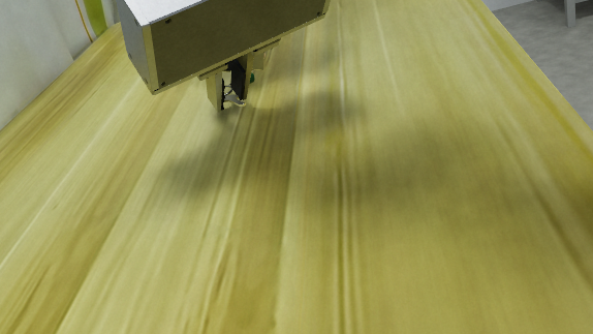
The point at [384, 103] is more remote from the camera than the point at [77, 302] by 12.8 centimetres.
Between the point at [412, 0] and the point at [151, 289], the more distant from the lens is the point at [412, 0].
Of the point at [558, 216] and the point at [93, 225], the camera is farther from the point at [93, 225].
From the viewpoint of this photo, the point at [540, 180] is 34.4 centimetres away.
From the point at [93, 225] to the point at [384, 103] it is 25.0 centimetres.
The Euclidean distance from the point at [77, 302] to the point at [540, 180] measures 28.6 centimetres.
